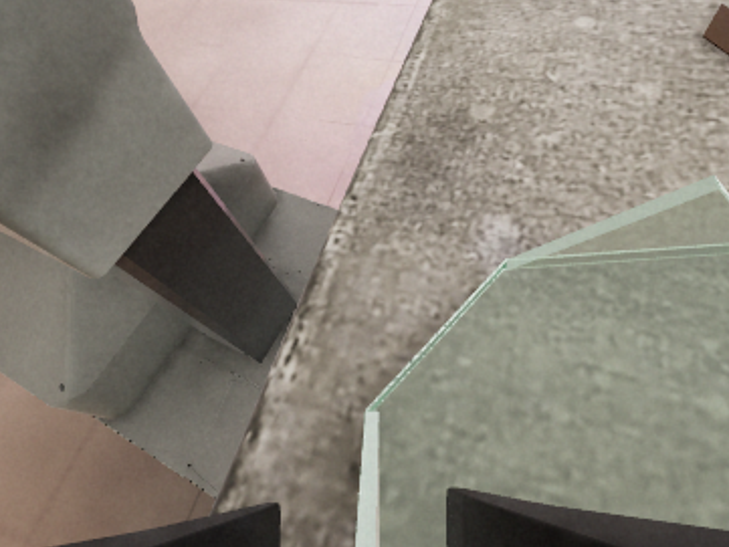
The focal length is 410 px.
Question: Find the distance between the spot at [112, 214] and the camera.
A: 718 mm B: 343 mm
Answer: B: 343 mm

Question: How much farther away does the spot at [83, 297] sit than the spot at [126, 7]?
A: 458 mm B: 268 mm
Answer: B: 268 mm

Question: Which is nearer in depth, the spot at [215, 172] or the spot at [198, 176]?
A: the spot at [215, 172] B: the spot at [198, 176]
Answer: B: the spot at [198, 176]

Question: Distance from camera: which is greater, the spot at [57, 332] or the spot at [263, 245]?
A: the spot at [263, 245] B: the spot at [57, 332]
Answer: A: the spot at [263, 245]

